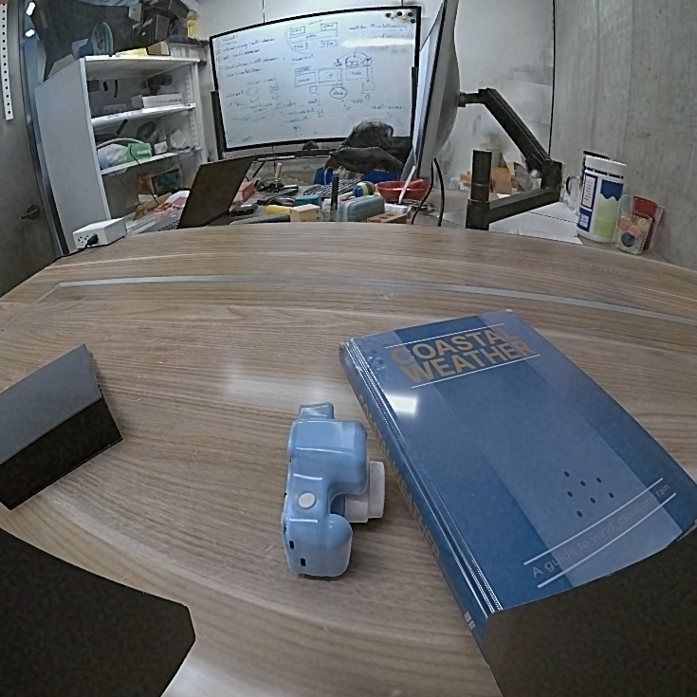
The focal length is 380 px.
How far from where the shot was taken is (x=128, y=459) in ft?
0.768

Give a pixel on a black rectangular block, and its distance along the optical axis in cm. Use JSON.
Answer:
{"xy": [52, 444], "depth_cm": 20.9}

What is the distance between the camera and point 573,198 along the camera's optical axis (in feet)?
3.544

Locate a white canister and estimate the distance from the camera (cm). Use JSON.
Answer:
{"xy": [592, 207], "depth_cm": 77.0}

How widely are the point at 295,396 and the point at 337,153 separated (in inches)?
63.70

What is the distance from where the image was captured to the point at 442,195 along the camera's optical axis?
2.476 feet

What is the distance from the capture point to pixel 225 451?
24.0 centimetres

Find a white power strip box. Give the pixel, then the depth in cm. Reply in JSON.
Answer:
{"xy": [107, 237], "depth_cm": 74.1}

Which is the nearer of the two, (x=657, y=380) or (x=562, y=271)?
(x=657, y=380)

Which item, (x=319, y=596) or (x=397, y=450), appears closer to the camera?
(x=319, y=596)

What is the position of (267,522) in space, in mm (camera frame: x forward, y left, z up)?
(194, 46, -97)

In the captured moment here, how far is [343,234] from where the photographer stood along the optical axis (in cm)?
61.3

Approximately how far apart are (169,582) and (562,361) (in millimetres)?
305

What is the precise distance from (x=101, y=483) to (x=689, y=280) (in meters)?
0.839

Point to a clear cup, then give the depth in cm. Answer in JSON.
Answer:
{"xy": [637, 230], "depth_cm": 70.5}

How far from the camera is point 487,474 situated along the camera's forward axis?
0.186 meters

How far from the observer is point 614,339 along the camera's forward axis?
327mm

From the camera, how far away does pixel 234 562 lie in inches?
6.81

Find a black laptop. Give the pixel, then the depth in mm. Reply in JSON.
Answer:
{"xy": [200, 206], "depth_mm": 902}

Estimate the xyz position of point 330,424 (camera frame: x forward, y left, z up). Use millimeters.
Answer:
(174, 8, -35)

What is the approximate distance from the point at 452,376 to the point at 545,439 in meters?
0.079

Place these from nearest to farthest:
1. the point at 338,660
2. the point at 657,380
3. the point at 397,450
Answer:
the point at 338,660 < the point at 397,450 < the point at 657,380
